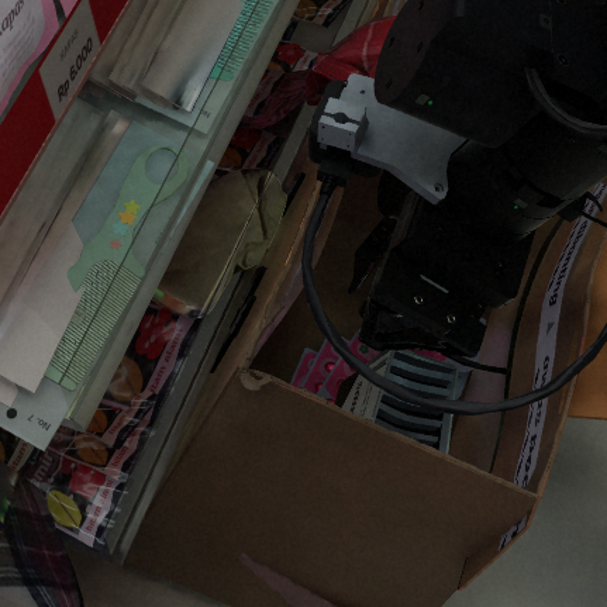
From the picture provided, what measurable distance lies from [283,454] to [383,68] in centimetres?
48.3

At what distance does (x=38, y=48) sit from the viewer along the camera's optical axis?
753 millimetres

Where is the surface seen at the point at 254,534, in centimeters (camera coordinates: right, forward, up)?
(-4.3, 114.6, -20.2)

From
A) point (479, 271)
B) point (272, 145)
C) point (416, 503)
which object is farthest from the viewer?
point (272, 145)

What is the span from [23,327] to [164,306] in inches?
11.76

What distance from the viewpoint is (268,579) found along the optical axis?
3.948 feet

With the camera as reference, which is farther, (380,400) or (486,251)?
(380,400)

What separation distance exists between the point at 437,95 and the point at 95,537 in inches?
21.98

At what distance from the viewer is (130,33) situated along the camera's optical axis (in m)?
0.997

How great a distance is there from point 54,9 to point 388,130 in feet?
0.708

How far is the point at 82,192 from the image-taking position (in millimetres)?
914

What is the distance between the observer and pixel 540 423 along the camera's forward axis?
1.063m

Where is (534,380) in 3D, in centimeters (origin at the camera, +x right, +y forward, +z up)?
(19.3, 111.3, -6.5)

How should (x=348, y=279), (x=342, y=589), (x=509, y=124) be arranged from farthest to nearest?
(x=348, y=279) → (x=342, y=589) → (x=509, y=124)

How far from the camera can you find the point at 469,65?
586mm

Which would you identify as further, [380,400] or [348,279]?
[348,279]

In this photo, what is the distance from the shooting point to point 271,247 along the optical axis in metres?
1.184

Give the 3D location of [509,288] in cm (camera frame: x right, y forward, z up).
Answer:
(10.6, 68.7, 0.8)

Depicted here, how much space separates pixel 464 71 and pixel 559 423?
49.0cm

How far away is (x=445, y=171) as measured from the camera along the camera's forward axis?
27.01 inches

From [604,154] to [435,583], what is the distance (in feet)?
1.944

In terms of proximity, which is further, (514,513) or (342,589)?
(342,589)

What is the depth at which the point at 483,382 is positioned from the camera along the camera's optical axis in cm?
136.3
